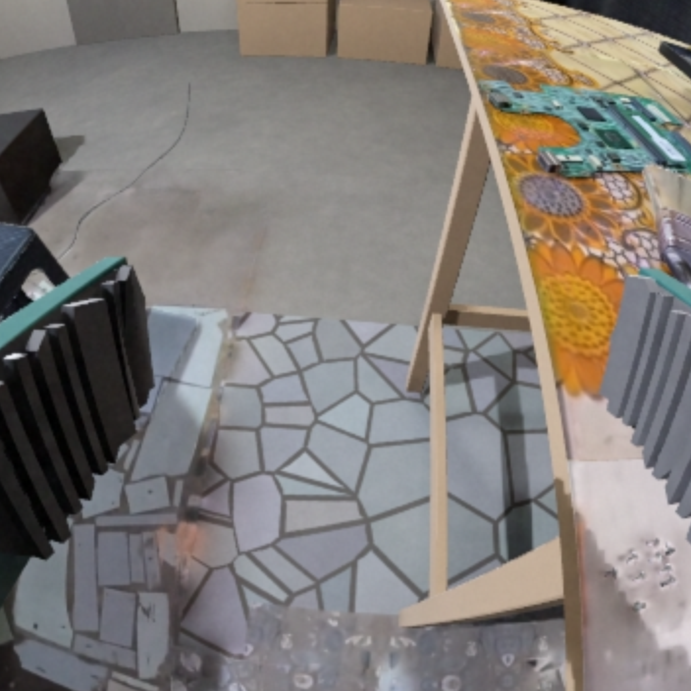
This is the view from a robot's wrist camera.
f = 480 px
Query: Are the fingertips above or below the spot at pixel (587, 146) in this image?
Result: below
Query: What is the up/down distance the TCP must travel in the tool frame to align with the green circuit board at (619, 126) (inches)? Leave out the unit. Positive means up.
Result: +1.5
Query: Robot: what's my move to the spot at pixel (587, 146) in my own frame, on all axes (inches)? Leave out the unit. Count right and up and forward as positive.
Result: +5.3, +0.9, +8.7
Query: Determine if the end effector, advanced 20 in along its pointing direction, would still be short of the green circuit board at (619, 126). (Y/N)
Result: N
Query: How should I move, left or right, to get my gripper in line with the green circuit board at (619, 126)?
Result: right
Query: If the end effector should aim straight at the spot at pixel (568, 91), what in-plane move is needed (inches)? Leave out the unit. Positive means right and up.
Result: +5.9, +2.5
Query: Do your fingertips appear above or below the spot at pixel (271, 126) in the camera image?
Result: below
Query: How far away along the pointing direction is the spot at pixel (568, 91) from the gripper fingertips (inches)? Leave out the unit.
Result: 11.7
